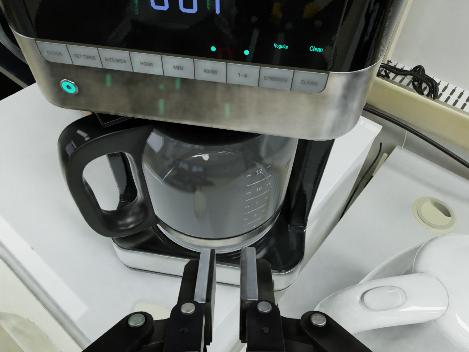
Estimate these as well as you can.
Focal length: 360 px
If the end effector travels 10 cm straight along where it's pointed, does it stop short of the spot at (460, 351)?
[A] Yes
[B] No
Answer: B
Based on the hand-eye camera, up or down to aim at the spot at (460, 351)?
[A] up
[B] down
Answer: B
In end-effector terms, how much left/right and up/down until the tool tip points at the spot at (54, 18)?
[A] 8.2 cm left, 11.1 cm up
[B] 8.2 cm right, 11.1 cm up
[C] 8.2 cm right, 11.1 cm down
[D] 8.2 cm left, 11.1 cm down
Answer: A
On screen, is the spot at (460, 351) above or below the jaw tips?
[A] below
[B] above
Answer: A
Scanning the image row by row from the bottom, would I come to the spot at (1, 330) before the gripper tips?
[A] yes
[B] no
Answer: A
